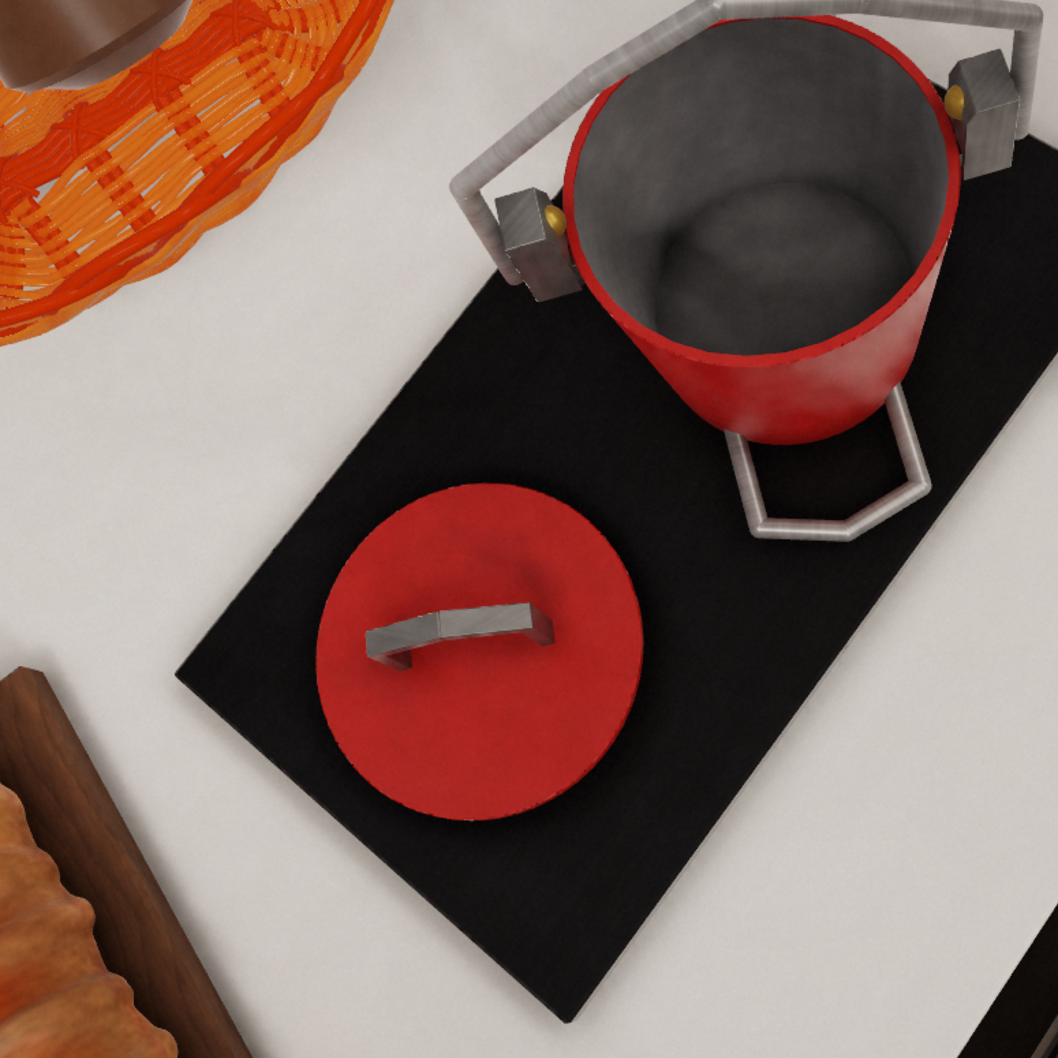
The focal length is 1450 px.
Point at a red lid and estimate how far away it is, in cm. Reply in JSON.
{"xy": [437, 679], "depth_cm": 28.2}
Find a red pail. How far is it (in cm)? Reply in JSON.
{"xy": [807, 172], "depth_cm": 29.0}
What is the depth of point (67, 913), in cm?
27.2
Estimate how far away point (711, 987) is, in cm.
26.8
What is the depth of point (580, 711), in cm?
27.4
